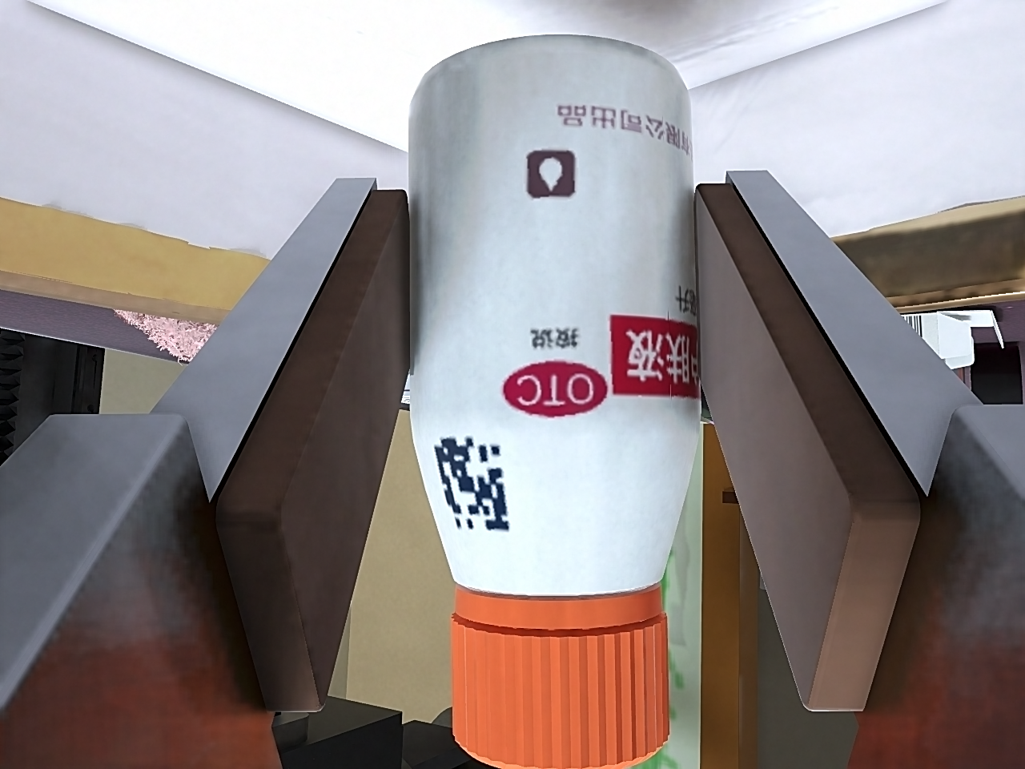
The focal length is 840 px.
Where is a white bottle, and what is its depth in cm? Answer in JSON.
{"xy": [582, 371], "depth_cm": 6.8}
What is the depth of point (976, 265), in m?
0.11
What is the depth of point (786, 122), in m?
0.13
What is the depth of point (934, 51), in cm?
11.3
